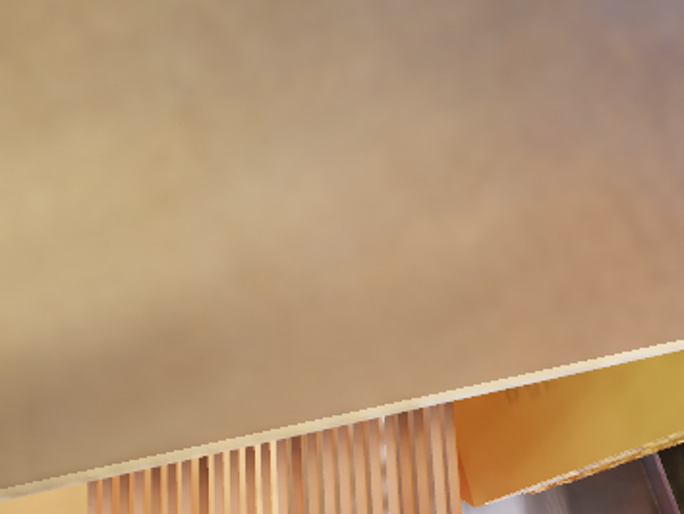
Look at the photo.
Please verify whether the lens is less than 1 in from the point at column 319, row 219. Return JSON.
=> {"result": false}
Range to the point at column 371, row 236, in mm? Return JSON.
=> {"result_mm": 72}
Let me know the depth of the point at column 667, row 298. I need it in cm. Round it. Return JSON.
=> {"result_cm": 8}
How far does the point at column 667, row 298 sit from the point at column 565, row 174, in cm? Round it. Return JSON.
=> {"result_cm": 1}
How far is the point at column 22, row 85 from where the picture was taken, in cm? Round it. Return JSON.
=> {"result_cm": 7}
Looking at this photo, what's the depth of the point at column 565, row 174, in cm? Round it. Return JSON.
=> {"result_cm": 8}
